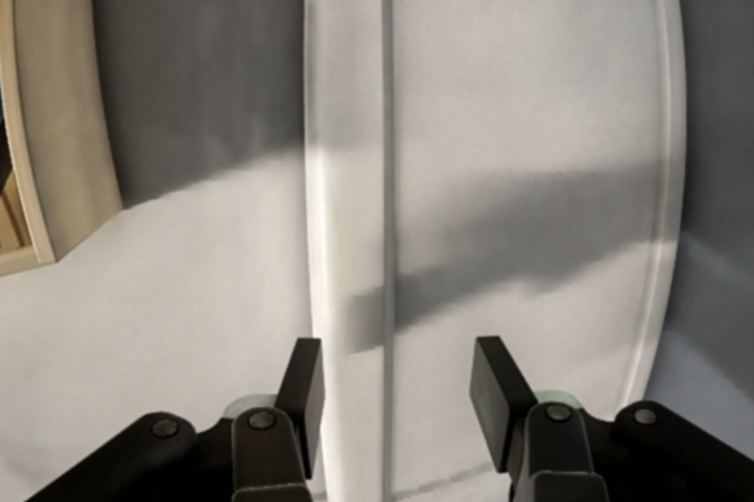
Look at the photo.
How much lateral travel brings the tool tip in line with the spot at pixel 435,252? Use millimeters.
Should be 14 mm right.
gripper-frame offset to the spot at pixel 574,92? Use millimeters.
The gripper should go 75 mm right, 86 mm up and 49 mm forward.
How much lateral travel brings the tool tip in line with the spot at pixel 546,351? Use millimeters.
Should be 71 mm right.
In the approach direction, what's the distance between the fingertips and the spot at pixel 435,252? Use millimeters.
About 30 mm, forward only.
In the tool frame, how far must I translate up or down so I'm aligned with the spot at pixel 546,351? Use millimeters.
In the tool frame, the vertical correction needed to align with the spot at pixel 546,351 is 28 mm down.
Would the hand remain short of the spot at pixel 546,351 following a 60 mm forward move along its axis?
no
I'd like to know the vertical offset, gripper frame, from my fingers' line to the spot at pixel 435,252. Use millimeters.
About 26 mm up.
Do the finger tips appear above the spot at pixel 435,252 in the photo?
No.
